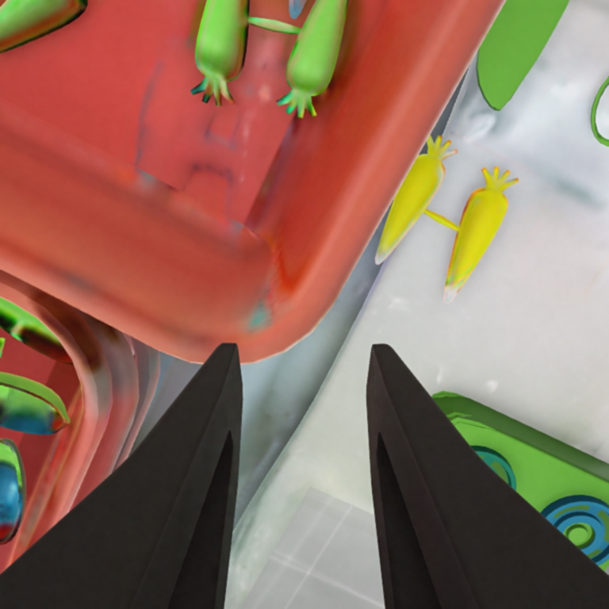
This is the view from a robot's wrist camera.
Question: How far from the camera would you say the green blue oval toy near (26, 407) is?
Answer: The depth of the green blue oval toy near (26, 407) is 15.5 centimetres.

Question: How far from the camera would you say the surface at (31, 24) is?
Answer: The depth of the surface at (31, 24) is 13.3 centimetres.

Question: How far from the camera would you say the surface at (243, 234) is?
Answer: The depth of the surface at (243, 234) is 15.1 centimetres.

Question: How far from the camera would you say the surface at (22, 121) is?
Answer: The depth of the surface at (22, 121) is 14.5 centimetres.

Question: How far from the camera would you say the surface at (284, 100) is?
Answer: The depth of the surface at (284, 100) is 13.4 centimetres.

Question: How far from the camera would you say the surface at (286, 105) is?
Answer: The depth of the surface at (286, 105) is 14.0 centimetres.

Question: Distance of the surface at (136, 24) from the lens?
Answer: The range from the camera to the surface at (136, 24) is 13.6 centimetres.

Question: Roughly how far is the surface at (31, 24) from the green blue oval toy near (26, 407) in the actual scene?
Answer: The Euclidean distance from the surface at (31, 24) to the green blue oval toy near (26, 407) measures 11.0 centimetres.

